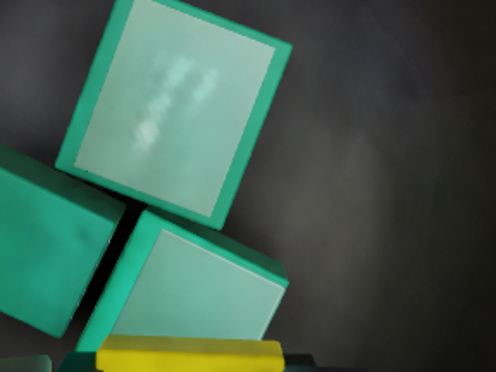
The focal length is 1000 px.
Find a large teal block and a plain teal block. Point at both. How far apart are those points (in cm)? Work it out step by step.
Large teal block: at (178, 78), depth: about 19.8 cm
Plain teal block: at (30, 262), depth: about 19.5 cm
Offset across the image: about 4.6 cm
Depth offset = 19.8 - 19.5 = 0.3 cm
Total distance = sqrt(offset across the image^2 + depth offset^2) = sqrt(4.6^2 + 0.3^2) = 4.6 cm
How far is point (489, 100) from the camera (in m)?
0.199
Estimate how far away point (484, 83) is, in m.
0.199
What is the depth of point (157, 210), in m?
0.211
